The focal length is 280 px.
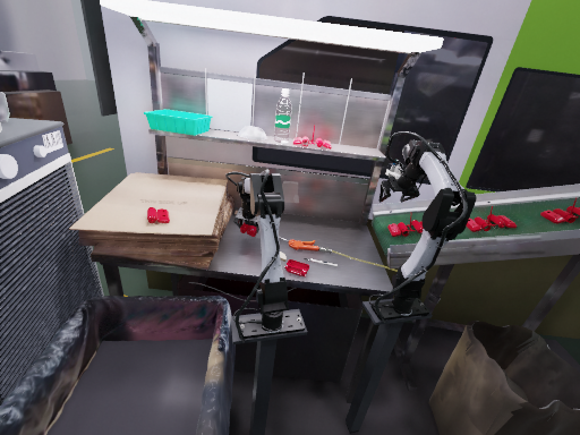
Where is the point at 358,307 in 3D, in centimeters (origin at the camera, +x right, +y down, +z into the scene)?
(33.2, 43.6, 135.9)

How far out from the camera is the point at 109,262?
105.7cm

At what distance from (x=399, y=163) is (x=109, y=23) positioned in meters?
1.412

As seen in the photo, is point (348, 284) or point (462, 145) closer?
point (348, 284)

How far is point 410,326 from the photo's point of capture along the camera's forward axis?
76.19 inches

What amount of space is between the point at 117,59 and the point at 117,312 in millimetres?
1149

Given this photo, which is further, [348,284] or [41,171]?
[348,284]

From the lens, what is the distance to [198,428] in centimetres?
68.9

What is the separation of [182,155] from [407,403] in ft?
5.788

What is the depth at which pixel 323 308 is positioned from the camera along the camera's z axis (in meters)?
1.285

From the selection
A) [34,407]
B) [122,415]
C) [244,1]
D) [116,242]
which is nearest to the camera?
[34,407]

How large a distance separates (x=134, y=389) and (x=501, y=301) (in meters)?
2.170

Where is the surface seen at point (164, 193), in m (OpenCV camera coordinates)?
(-0.556, -0.108, 1.247)

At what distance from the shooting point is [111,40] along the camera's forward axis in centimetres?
129.3

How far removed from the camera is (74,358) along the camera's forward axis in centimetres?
89.9

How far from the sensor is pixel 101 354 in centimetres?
102.2

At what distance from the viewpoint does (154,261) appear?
106.3 cm

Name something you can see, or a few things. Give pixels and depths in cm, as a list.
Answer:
- clear water bottle (284, 111): 123.1 cm
